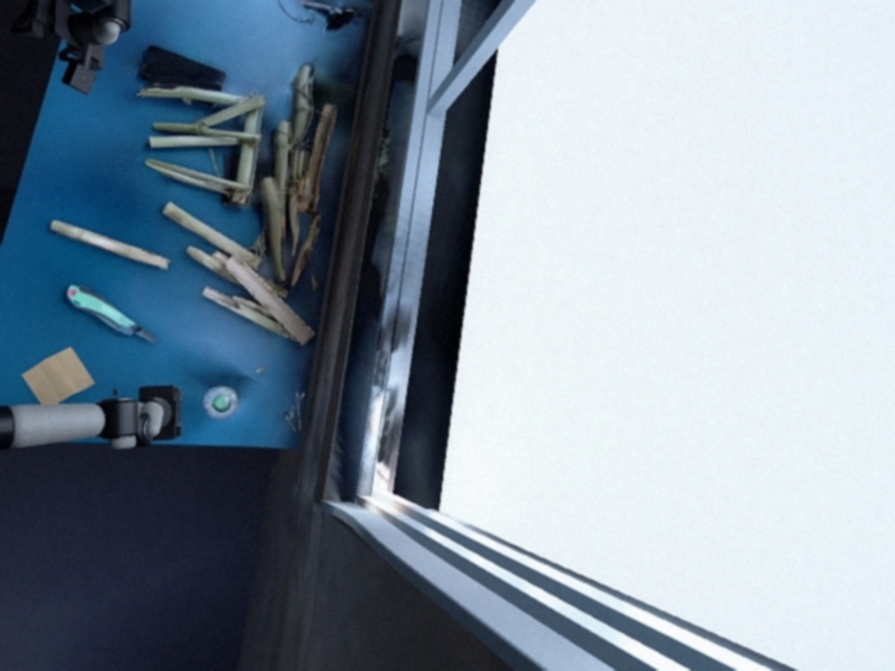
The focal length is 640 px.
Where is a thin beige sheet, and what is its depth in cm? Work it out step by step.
Location: (49, 380)
Edges: (45, 359), (69, 396)
Size in pixels = √((69 - 45)² + (396 - 359)²) = 44 px
Actual size ≈ 8.6 cm
Distance from the camera = focal length · actual size / size in pixels = 640 · 8.6 / 44 = 125.1 cm
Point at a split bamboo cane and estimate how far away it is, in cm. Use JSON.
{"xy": [246, 311], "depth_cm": 137.9}
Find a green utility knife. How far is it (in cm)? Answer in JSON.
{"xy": [81, 301], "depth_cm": 127.5}
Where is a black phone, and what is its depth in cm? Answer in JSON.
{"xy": [200, 74], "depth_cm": 141.2}
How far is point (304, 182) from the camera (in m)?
1.421
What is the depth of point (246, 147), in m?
1.404
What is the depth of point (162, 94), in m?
1.352
